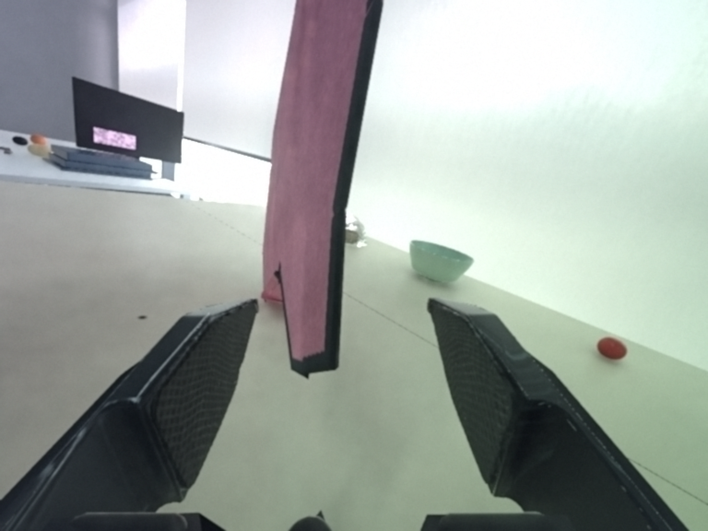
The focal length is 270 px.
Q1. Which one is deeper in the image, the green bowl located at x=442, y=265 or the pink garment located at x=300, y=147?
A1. green bowl

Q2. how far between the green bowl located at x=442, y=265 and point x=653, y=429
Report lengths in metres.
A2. 0.321

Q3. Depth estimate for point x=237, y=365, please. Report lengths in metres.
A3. 0.081

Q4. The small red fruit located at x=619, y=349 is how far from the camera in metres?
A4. 0.386

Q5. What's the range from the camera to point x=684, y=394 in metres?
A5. 0.353

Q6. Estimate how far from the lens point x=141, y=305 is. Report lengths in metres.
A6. 0.258

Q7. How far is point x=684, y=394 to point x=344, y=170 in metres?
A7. 0.535

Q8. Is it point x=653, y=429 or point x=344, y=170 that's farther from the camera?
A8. point x=653, y=429

